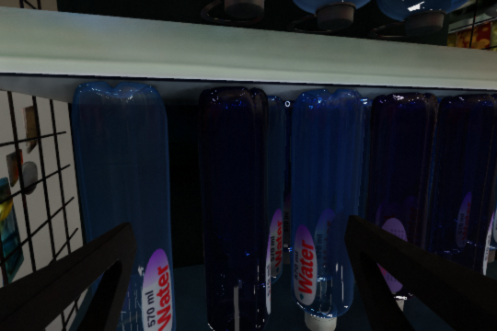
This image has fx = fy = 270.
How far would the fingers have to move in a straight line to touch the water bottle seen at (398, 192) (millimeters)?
210 millimeters
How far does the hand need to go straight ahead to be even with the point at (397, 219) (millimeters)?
115 millimeters
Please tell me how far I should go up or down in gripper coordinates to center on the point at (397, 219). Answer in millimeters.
down by 95 millimeters
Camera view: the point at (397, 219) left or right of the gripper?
right
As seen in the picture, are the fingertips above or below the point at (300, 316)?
above
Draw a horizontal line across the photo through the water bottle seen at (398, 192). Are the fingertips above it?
no
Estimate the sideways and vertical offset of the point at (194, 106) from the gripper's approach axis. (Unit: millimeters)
left by 71 millimeters, down by 51 millimeters
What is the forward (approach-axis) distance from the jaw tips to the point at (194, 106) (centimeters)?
34.9 centimeters
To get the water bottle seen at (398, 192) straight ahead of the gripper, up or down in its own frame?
down
